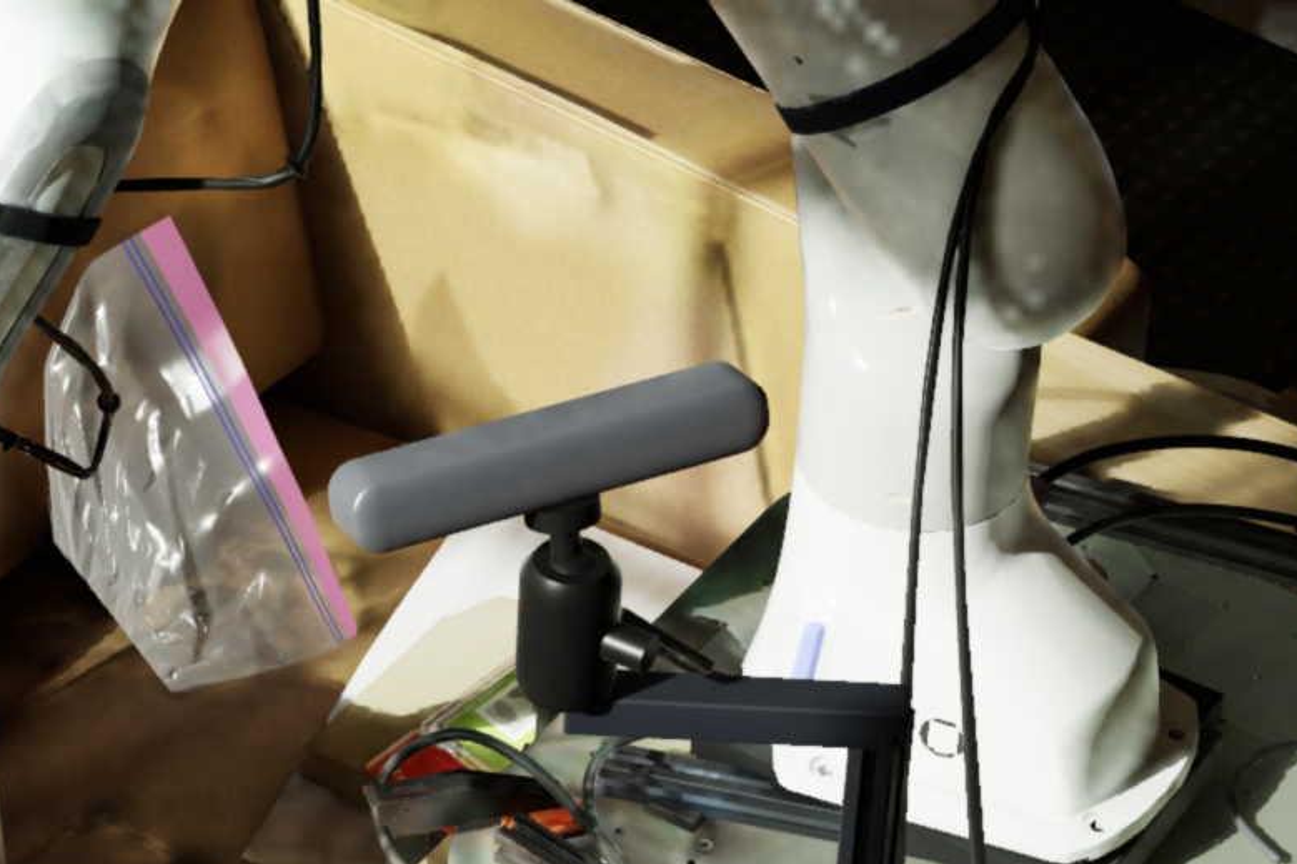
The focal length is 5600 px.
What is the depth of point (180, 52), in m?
3.27
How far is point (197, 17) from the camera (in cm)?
327.7
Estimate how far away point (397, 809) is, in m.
2.65
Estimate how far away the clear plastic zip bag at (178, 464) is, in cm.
328.0
